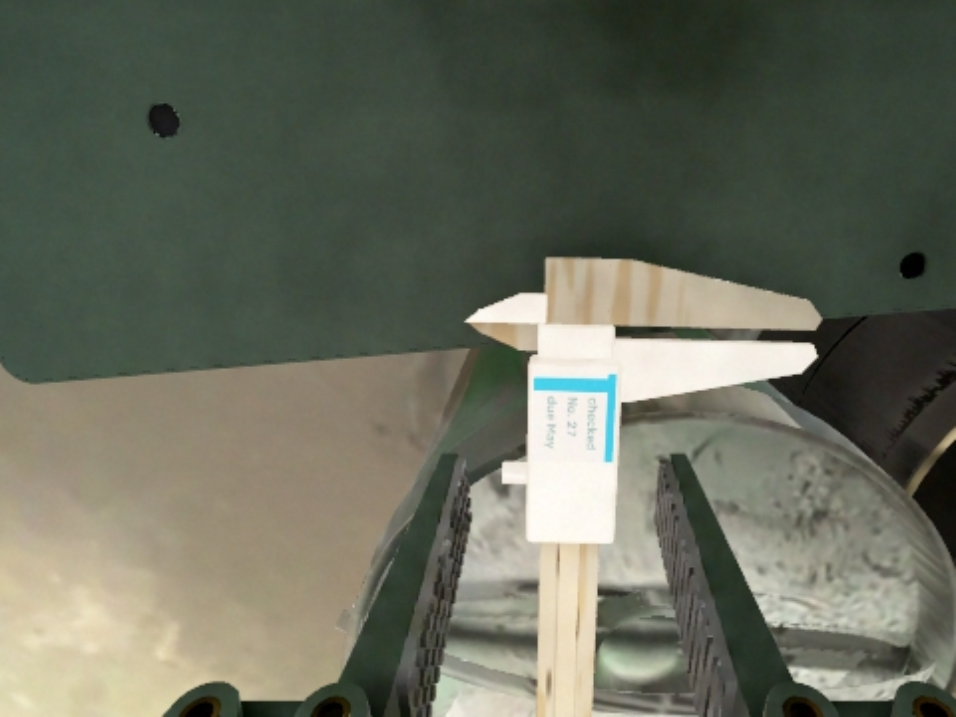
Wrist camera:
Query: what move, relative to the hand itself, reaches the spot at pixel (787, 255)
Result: right by 9.6 centimeters, up by 4.0 centimeters and forward by 10.7 centimeters
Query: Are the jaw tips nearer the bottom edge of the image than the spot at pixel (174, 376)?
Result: yes
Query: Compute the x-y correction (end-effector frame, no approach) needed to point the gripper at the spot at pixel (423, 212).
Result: left by 5.6 centimeters and up by 5.9 centimeters
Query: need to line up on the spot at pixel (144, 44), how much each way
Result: left by 15.2 centimeters and up by 11.9 centimeters
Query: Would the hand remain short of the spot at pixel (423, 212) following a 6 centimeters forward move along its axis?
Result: yes
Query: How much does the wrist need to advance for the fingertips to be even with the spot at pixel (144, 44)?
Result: 10.2 centimeters
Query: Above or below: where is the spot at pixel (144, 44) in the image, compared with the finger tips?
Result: above
